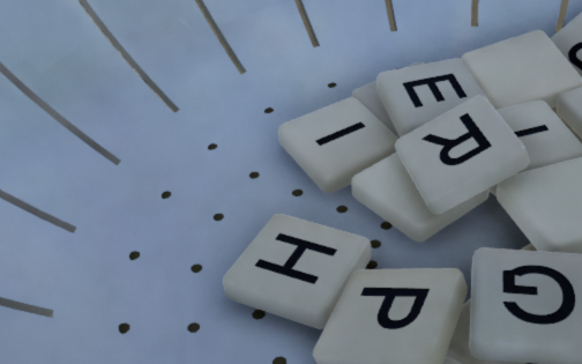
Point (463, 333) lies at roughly 10.1 cm from the camera.
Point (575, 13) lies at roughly 15.9 cm from the camera.
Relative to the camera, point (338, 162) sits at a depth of 13.7 cm.
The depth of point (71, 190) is 12.6 cm.
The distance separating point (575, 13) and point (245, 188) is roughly 8.5 cm.
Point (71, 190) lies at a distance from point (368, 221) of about 5.2 cm.
